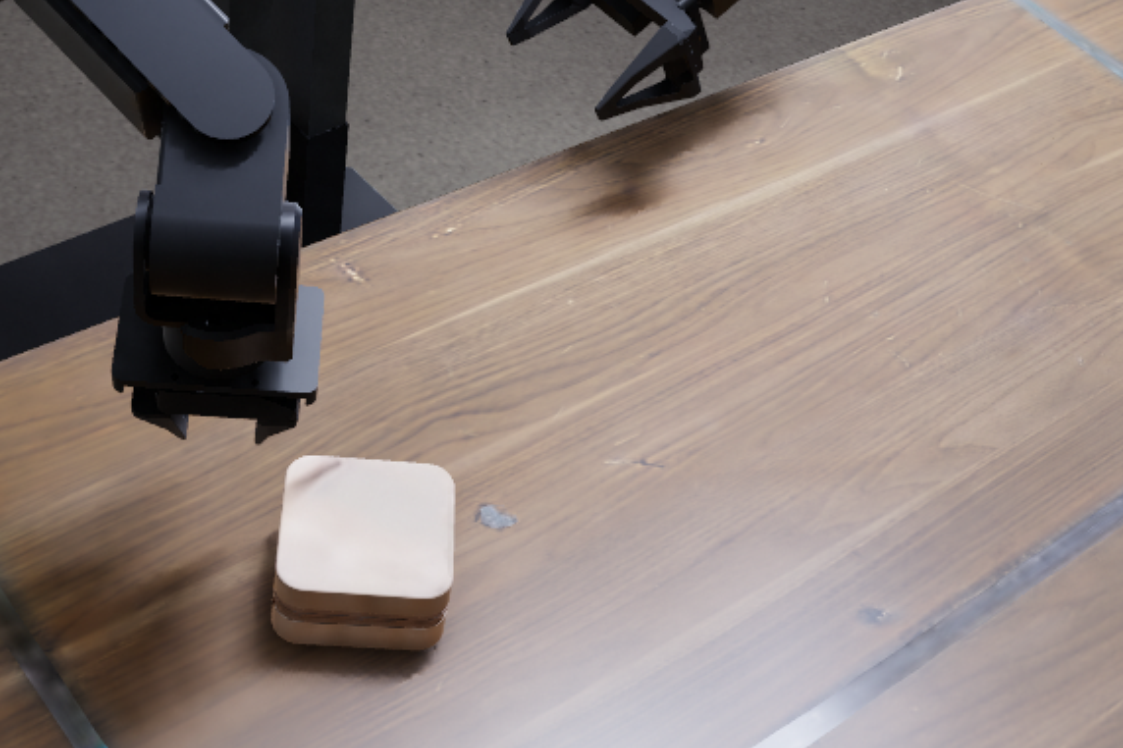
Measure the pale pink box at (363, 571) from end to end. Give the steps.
Physical size ≈ 10.8 cm
Opposite edges: (358, 647), (372, 459)
Size in the image = √((372 − 358)² + (647 − 459)²) = 189 px
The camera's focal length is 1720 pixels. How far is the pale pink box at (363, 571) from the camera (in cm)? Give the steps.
Distance from the camera = focal length × physical size / size in the image = 1720 × 10.8 / 189 = 98.3 cm
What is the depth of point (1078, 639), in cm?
102.8
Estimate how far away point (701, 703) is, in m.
0.96
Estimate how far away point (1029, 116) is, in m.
1.42
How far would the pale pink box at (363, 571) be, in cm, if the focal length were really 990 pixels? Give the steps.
Distance from the camera = focal length × physical size / size in the image = 990 × 10.8 / 189 = 56.6 cm
